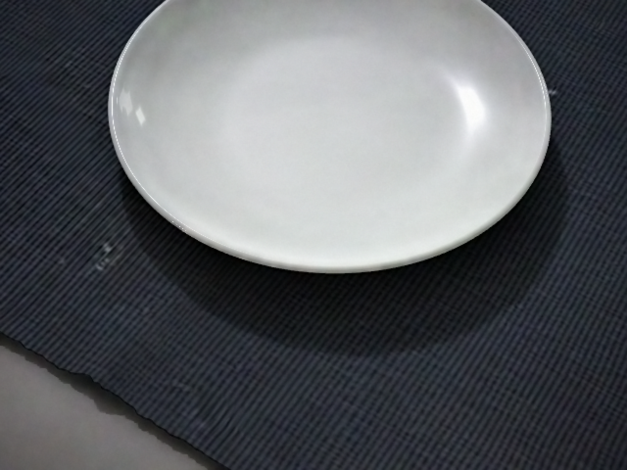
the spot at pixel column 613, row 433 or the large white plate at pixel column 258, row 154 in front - The spot at pixel column 613, row 433.
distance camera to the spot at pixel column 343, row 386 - 46.9 centimetres.
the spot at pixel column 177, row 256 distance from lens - 50.5 centimetres.
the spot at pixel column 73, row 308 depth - 48.6 centimetres.
